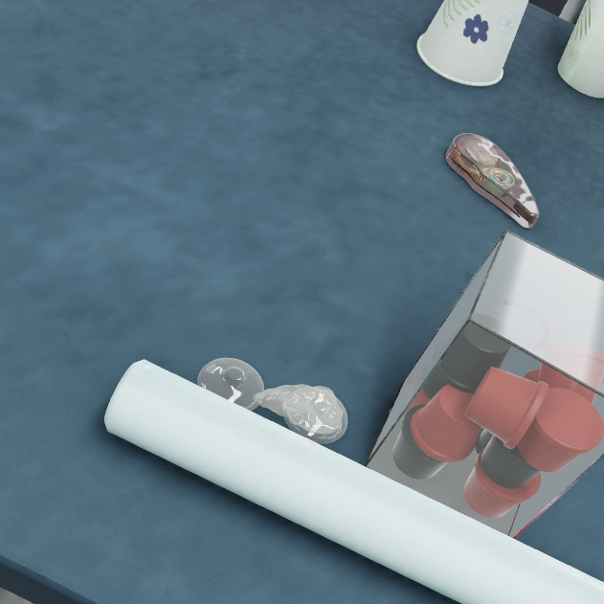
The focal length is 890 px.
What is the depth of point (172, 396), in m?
0.39
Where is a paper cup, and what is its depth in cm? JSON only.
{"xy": [470, 40], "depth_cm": 68.7}
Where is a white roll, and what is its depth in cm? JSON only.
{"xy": [557, 592], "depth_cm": 38.8}
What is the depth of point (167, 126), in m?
0.57
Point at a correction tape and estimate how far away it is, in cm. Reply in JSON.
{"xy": [467, 155], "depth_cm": 62.1}
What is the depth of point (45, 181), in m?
0.51
